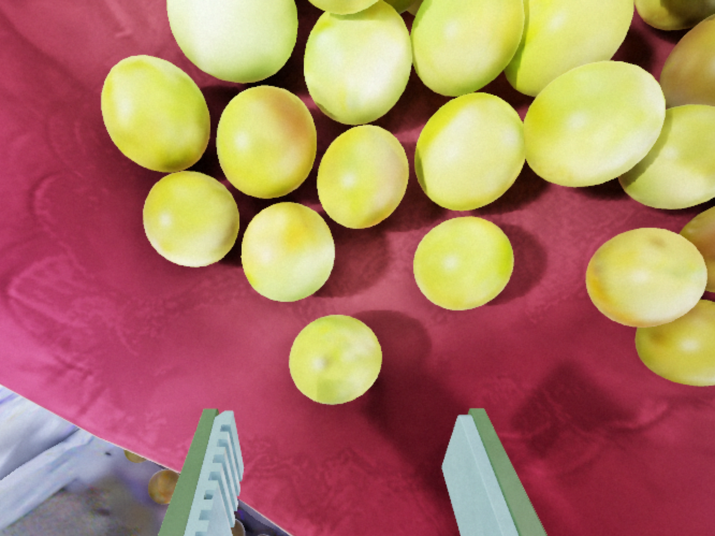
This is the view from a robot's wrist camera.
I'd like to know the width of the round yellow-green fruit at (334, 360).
0.031m.
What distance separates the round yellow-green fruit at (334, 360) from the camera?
0.124m.
